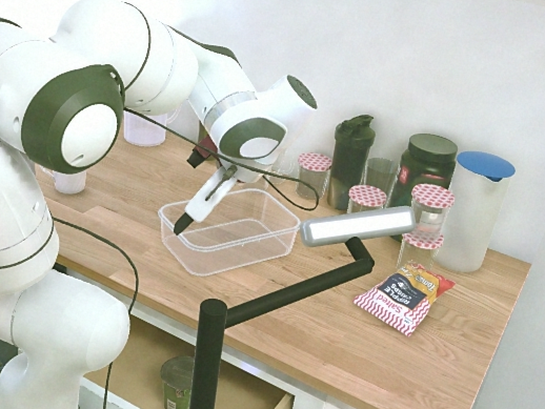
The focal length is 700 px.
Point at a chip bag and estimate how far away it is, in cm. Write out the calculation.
Position in the image: (392, 295)
Edge pixels: (388, 277), (427, 312)
Size in the image = √((427 − 388)² + (312 − 277)²) = 52 px
Real size ≈ 10.1 cm
Depth = focal length × real size ÷ size in the image = 700 × 10.1 ÷ 52 = 136.0 cm
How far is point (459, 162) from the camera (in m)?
1.448
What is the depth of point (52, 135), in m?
0.644
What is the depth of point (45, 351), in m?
0.870
